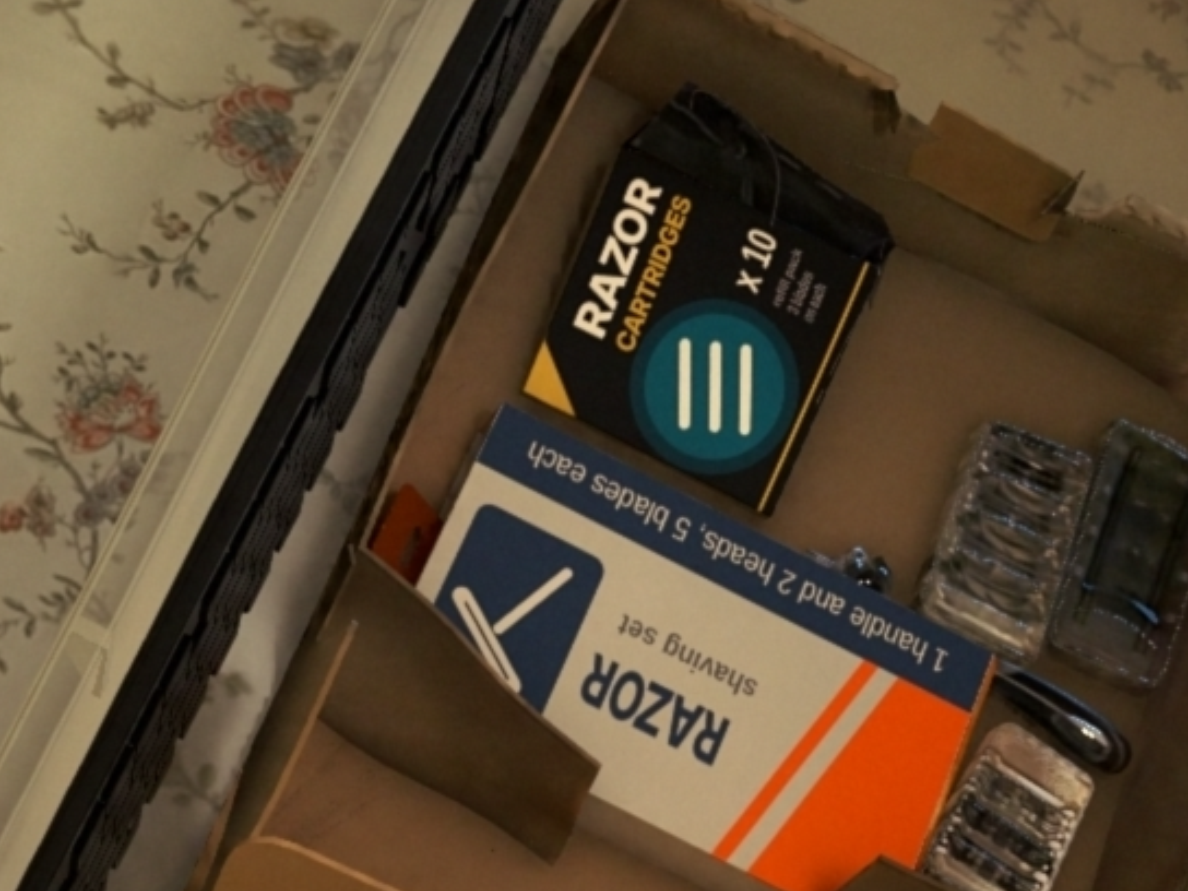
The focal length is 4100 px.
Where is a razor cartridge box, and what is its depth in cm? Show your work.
Position in the image: (776, 267)
Edges: (635, 452), (783, 146)
Apparent size = √((783 − 635)² + (452 − 146)²) = 340 px
Actual size ≈ 11.4 cm
Depth = focal length × actual size / apparent size = 4100 × 11.4 / 340 = 137.5 cm
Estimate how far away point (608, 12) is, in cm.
135.7
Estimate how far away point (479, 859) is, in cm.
130.8
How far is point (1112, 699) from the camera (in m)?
1.399
